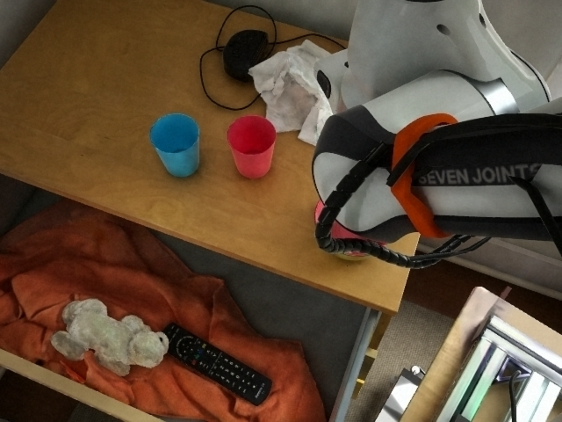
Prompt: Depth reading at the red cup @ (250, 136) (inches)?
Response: roughly 35.3 inches

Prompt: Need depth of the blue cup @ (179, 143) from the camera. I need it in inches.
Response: roughly 35.9 inches

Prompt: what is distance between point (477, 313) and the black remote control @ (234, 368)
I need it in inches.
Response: roughly 16.1 inches

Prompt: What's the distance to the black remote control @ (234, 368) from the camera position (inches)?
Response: roughly 36.9 inches

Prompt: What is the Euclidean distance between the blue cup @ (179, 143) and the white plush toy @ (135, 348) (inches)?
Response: roughly 13.5 inches

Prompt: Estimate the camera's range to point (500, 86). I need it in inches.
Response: roughly 14.8 inches

